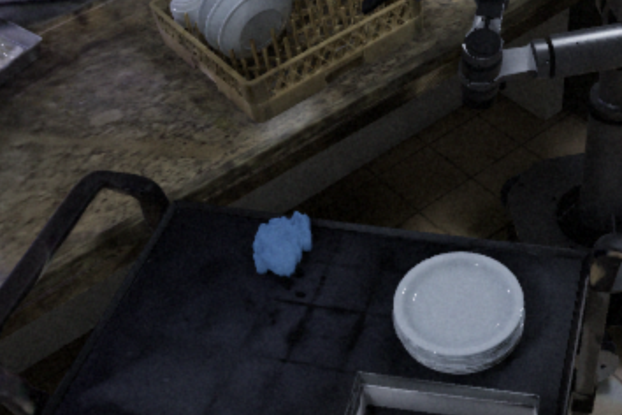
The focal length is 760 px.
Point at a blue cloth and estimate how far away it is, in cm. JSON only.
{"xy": [289, 240], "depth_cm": 137.2}
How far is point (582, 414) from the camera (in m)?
1.602
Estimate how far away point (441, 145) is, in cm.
286.4
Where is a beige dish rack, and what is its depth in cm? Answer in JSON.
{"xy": [405, 27], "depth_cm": 181.4}
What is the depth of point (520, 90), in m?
2.872
